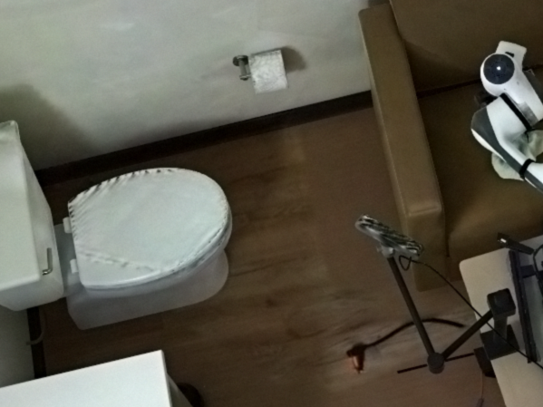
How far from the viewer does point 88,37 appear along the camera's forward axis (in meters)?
4.030

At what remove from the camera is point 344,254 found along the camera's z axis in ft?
14.775

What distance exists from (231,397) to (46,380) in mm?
942

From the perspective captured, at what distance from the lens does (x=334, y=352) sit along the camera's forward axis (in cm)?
437.2

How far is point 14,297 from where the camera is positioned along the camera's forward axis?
12.973 ft

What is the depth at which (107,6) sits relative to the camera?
153.85 inches

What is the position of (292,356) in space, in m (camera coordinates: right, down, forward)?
(0.067, 0.492, 4.387)

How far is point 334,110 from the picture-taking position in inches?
184.81

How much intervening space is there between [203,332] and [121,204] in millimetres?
549

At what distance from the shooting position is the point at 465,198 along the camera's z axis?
13.180 feet

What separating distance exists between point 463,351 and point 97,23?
1.527 metres

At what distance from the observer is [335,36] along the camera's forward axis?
427.7 centimetres

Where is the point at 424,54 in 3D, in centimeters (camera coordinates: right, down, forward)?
(45.9, -44.6, 407.5)

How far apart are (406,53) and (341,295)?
0.862 metres

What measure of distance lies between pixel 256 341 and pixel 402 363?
0.479 meters

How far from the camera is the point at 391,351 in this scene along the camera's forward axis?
14.251 feet

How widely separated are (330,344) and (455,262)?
522 mm

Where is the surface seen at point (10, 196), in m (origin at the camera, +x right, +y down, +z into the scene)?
(-0.733, -0.021, 3.856)
